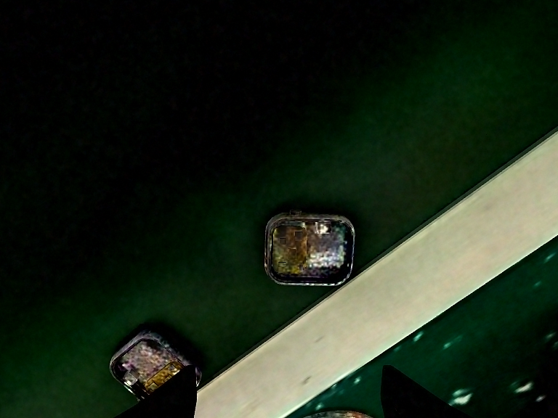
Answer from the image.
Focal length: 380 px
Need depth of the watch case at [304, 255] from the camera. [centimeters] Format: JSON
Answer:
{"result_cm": 19.8}
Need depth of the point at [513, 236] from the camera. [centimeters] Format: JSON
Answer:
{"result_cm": 19.9}
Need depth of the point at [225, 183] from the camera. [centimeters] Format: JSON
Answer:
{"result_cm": 19.5}
